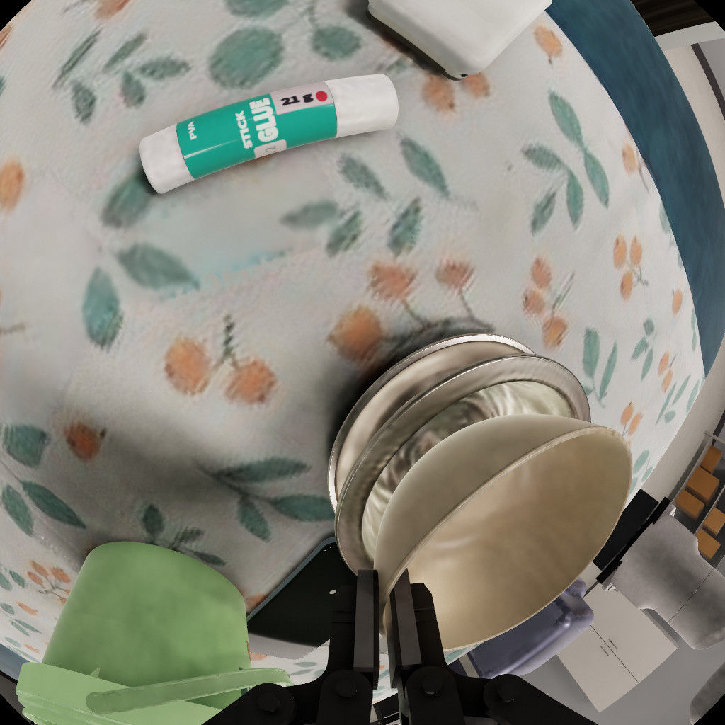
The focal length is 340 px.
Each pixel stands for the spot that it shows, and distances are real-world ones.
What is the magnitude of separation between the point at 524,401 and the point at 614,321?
10.5 centimetres

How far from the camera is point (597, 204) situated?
0.157 metres

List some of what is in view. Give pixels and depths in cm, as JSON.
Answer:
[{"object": "beige bowl", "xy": [504, 524], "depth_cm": 15.5}]

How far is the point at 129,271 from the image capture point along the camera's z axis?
0.112 meters

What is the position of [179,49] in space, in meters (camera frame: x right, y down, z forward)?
(-0.078, -0.134, 0.085)

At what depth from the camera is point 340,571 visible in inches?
7.14

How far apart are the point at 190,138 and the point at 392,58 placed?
98 mm

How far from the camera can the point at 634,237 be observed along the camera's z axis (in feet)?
0.565

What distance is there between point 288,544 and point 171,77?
0.797ft

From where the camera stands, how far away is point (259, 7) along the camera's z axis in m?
0.086

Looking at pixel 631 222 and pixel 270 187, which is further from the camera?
pixel 631 222

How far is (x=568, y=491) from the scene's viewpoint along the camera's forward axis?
0.137 metres

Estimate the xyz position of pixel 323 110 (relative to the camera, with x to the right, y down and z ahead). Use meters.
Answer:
(-0.013, -0.086, 0.093)

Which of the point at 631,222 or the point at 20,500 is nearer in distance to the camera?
the point at 20,500

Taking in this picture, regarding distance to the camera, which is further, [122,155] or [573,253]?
[573,253]

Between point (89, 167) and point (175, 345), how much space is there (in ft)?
0.295

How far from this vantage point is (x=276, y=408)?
147 millimetres

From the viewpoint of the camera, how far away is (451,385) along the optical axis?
0.357 feet
